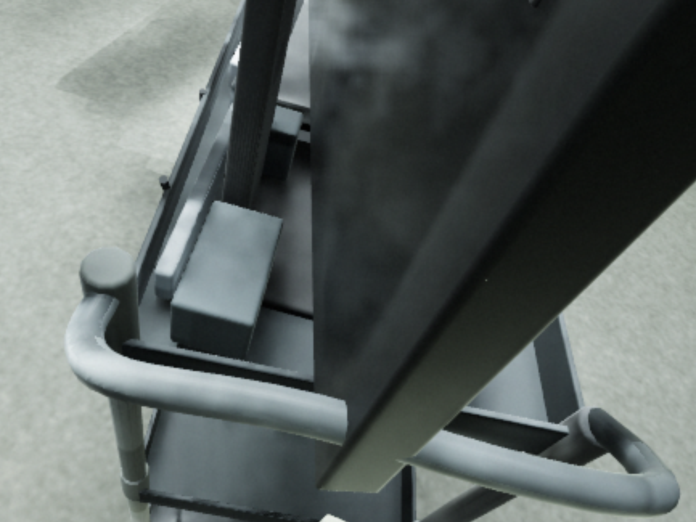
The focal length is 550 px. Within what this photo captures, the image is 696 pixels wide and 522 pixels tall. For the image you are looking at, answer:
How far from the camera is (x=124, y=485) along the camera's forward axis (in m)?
0.618

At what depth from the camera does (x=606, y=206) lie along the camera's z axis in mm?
131

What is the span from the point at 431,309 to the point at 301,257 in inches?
12.91

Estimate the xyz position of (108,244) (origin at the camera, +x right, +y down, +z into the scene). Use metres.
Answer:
(-0.628, -0.043, 1.397)

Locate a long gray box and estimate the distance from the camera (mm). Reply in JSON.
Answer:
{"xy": [224, 277], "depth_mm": 395}

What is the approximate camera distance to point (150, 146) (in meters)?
1.650

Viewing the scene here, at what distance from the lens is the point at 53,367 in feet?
3.835

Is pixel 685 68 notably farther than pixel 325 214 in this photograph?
No

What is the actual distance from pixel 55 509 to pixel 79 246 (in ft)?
2.107

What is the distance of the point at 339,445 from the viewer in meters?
0.256

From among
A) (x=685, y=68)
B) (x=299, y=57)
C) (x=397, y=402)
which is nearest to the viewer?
(x=685, y=68)

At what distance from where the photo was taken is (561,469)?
274mm

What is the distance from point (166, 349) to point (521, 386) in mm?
297

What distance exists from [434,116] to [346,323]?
0.119m

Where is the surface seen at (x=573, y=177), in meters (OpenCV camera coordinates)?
(0.048, -0.018, 0.123)

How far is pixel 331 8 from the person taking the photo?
44.7 cm

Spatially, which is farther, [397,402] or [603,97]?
[397,402]

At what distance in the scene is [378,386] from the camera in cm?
21.3
